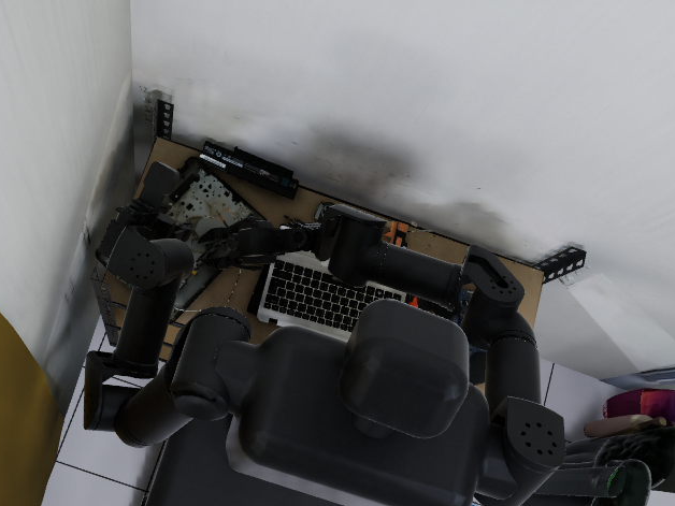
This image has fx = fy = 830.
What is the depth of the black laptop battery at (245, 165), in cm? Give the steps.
Actual size ≈ 20.8 cm
Edges: (203, 148), (297, 186)
Size in pixels = √((297 − 203)² + (186 − 148)²) = 101 px
Depth = focal length × actual size ÷ size in pixels = 830 × 20.8 ÷ 101 = 170.9 cm
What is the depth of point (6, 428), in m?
1.309
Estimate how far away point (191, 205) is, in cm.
166.0
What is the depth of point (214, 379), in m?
1.097
